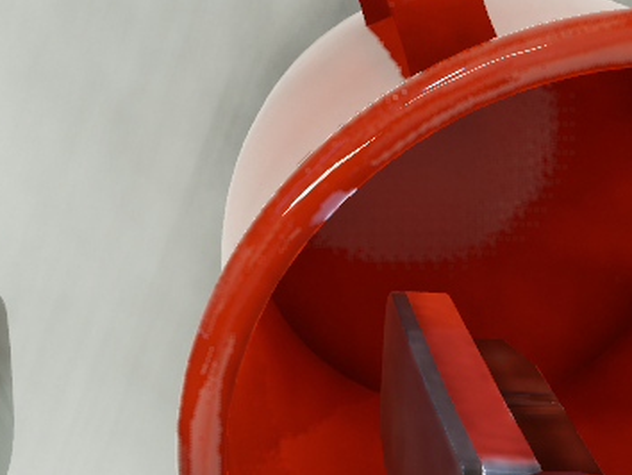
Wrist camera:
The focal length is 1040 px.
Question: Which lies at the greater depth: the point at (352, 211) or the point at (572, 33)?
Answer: the point at (352, 211)

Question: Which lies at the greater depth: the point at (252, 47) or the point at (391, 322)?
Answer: the point at (252, 47)

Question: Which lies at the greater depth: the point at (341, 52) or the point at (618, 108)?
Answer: the point at (618, 108)

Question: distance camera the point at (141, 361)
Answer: around 0.190 m

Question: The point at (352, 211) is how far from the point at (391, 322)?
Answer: around 0.064 m

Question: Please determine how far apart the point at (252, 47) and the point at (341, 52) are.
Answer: around 0.036 m

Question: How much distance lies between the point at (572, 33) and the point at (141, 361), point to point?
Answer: around 0.119 m

